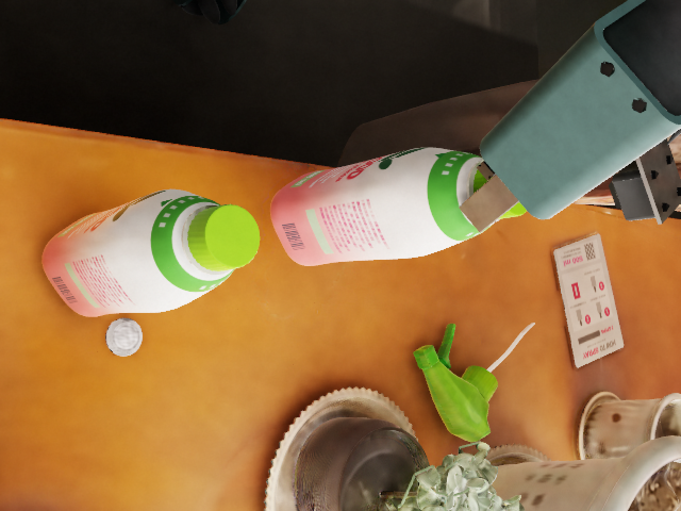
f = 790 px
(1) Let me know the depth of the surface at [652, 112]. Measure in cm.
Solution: roughly 25.9 centimeters
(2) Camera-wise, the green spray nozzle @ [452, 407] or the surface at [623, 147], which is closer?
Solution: the surface at [623, 147]
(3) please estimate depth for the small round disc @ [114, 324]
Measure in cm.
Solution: roughly 52.2 centimeters
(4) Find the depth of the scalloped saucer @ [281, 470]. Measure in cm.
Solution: roughly 59.1 centimeters
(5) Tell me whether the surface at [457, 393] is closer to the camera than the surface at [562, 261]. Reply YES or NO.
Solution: YES
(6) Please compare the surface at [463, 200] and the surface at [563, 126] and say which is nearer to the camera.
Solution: the surface at [563, 126]
